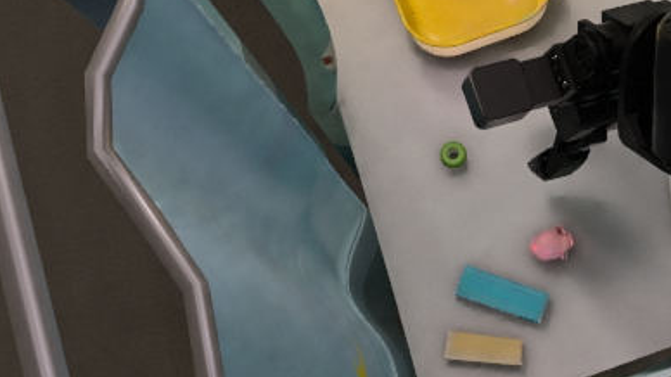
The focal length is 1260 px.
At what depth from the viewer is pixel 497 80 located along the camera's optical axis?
1019mm

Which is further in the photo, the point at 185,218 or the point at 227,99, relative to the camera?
the point at 227,99

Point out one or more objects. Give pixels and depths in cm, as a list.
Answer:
- pink pig toy (549, 239): 128.1 cm
- pale yellow block (498, 353): 128.2 cm
- teal block (474, 281): 129.8 cm

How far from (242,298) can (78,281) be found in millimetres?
1554

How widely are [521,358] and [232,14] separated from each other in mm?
1088

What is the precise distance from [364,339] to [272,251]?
20.6 centimetres

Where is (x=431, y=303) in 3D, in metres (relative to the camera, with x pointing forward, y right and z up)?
(1.314, 0.100, -0.120)

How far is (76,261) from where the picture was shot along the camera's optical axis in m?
2.15

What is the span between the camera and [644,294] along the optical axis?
50.55 inches

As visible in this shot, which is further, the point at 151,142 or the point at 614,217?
the point at 614,217

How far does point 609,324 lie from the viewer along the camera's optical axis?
1.28 meters

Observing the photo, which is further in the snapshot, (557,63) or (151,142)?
(557,63)

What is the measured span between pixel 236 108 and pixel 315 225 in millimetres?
368

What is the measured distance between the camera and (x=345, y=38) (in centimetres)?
137.6

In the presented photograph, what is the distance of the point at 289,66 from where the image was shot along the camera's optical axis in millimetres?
2155

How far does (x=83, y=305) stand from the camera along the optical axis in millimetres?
2138

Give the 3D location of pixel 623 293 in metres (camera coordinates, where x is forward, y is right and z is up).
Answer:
(1.287, 0.297, -0.108)

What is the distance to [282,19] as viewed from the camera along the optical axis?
109.6 centimetres
